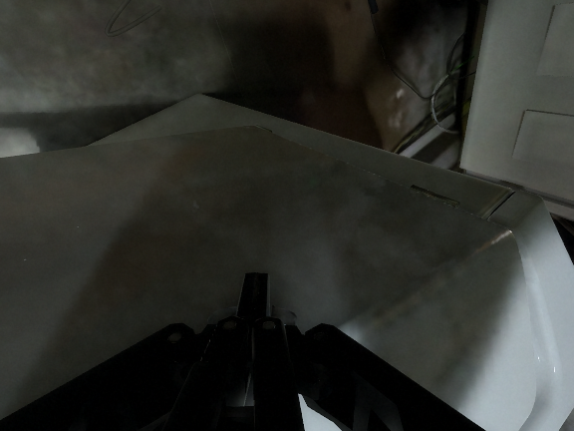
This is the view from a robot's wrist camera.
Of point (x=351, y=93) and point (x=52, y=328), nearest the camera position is point (x=52, y=328).
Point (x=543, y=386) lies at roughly 10.1 inches from the camera.
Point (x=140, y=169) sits 12.7 inches from the camera.
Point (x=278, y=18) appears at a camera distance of 34.9 inches.
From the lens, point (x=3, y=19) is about 22.4 inches away.
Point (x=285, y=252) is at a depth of 7.8 inches.
